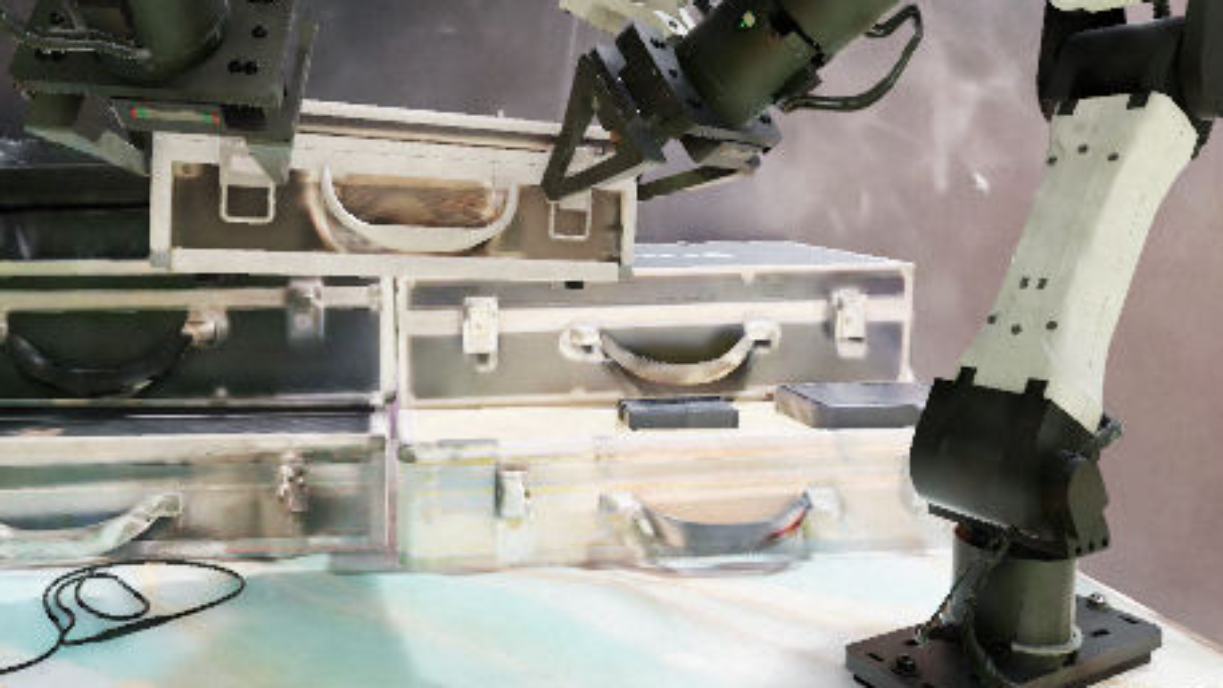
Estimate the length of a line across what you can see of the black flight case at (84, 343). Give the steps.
Actual size: about 11.8 cm
Opposite edges: (84, 259), (85, 403)
Apparent size = sqrt((85 - 84)^2 + (403 - 259)^2) = 144 px
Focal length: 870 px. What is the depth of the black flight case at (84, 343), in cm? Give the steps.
Depth = focal length * actual size / apparent size = 870 * 11.8 / 144 = 71.3 cm
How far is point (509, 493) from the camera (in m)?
0.631
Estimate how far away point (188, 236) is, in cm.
42.7
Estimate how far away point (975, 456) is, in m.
0.468
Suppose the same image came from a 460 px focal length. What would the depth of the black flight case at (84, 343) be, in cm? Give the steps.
Depth = focal length * actual size / apparent size = 460 * 11.8 / 144 = 37.7 cm
